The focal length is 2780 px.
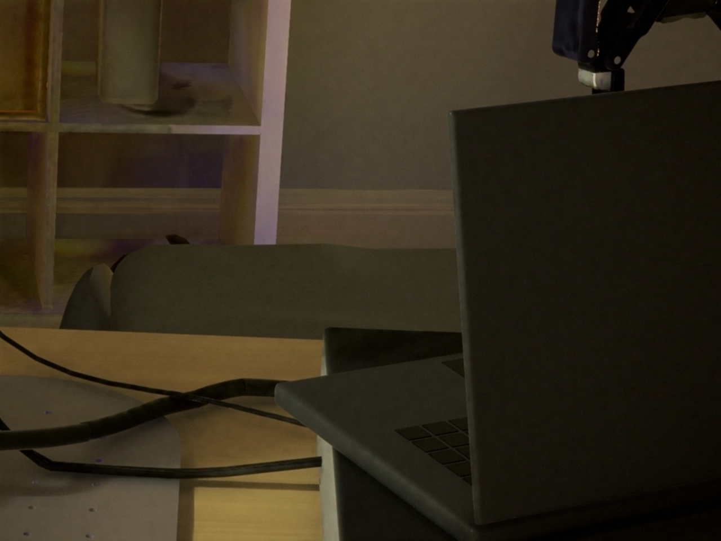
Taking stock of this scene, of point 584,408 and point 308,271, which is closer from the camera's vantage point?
point 584,408

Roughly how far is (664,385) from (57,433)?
432mm

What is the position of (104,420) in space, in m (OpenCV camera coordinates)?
(-0.170, 0.100, 1.841)

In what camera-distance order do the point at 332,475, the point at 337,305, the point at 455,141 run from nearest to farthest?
the point at 455,141, the point at 332,475, the point at 337,305

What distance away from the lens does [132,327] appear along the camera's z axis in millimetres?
3358

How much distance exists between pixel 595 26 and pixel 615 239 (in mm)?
120

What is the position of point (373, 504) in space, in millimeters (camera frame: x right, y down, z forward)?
(7, 133, 1587)

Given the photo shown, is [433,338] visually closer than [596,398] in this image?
No

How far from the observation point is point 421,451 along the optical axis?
162.3 centimetres

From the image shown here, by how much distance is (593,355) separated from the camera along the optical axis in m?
1.552

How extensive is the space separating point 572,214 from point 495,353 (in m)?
0.090

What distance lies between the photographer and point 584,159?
5.050 ft

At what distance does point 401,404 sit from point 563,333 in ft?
0.585

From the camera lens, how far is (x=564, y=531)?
1562mm

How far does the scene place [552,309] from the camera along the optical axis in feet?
5.038

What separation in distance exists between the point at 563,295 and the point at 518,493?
112 mm

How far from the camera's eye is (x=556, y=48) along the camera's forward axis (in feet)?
5.085

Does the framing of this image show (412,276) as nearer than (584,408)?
No

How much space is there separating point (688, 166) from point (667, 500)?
19.2 cm

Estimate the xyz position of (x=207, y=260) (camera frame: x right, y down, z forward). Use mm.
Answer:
(-192, -13, 3468)

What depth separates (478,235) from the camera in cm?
150.7

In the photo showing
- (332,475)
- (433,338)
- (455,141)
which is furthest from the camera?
(433,338)

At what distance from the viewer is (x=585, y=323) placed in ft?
5.076
